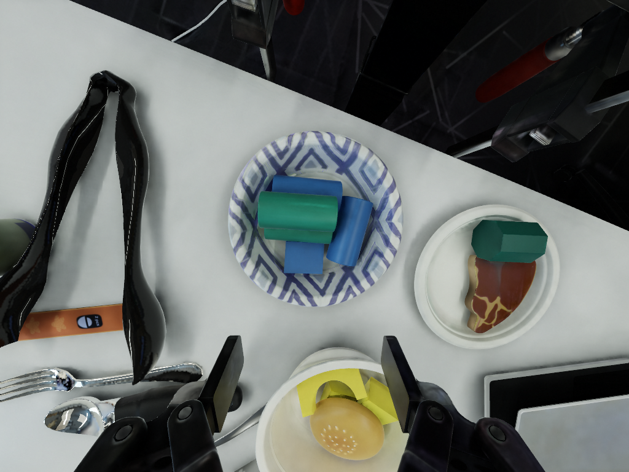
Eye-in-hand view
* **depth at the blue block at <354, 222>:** 196 millimeters
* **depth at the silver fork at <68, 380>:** 227 millimeters
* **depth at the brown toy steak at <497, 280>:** 231 millimeters
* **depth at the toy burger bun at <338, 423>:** 210 millimeters
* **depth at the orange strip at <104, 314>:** 224 millimeters
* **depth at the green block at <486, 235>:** 215 millimeters
